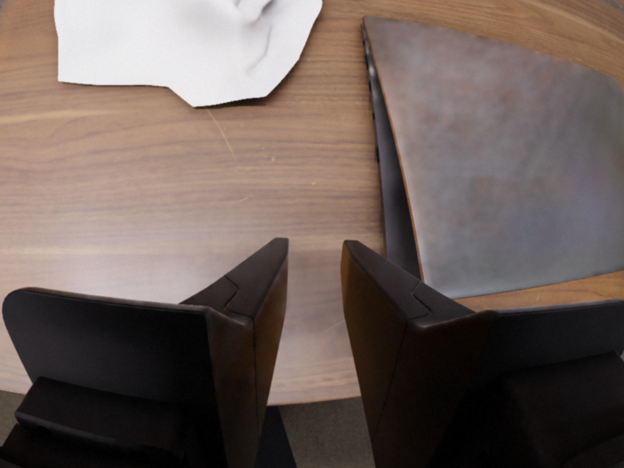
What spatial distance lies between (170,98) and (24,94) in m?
0.134

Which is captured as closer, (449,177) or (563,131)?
(449,177)

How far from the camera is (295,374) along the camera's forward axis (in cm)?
25.2

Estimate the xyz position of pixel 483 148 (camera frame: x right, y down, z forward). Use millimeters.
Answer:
(123, -59, 245)

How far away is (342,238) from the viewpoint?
26.8cm

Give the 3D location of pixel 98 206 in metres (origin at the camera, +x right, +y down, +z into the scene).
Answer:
(-0.151, -0.018, 0.237)

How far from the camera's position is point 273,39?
0.257 meters

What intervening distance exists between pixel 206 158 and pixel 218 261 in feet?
0.240

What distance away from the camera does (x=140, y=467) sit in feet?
0.119

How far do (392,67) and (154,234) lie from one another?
21.0cm

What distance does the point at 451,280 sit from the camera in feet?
0.679

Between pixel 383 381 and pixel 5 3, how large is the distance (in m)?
0.435

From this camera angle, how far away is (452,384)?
0.149 ft

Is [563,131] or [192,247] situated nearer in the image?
[192,247]

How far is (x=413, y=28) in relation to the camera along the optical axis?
0.918 ft

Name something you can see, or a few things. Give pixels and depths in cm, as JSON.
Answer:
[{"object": "white cloth", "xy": [173, 11], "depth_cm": 22.5}, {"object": "laptop", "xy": [522, 193], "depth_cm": 23.9}]

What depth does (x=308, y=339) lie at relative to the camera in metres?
0.256

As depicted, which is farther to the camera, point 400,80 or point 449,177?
point 400,80
